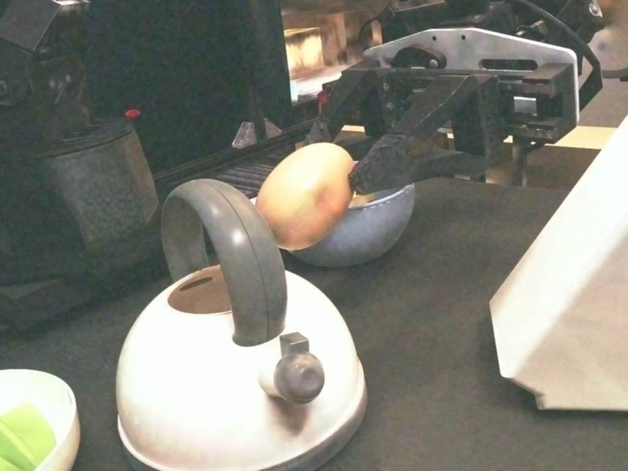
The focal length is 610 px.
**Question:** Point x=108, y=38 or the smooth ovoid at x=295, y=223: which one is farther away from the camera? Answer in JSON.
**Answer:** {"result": "point x=108, y=38"}

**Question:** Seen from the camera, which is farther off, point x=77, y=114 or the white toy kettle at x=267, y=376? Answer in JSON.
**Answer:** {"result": "point x=77, y=114"}

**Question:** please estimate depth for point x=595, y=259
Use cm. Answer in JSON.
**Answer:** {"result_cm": 25.0}

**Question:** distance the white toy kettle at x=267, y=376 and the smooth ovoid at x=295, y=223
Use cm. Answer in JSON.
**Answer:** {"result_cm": 7.6}

